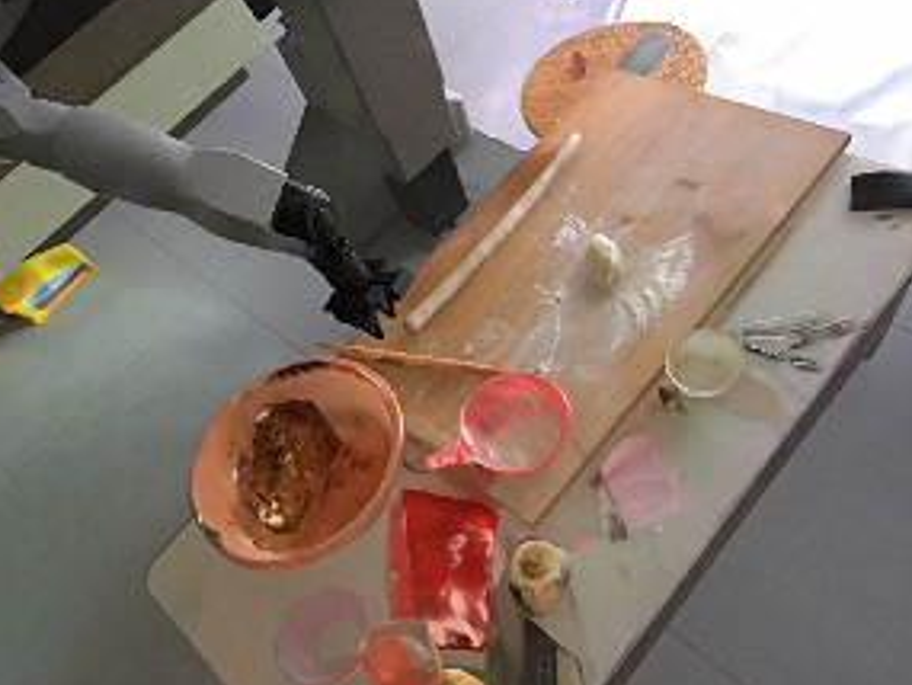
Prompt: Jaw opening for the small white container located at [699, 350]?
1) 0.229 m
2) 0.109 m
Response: 2)

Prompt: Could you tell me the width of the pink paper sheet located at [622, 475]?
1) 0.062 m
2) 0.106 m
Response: 2)

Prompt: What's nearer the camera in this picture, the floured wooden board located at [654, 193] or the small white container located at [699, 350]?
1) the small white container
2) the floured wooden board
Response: 1)

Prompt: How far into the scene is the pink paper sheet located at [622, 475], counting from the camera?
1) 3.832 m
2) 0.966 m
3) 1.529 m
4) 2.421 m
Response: 2)

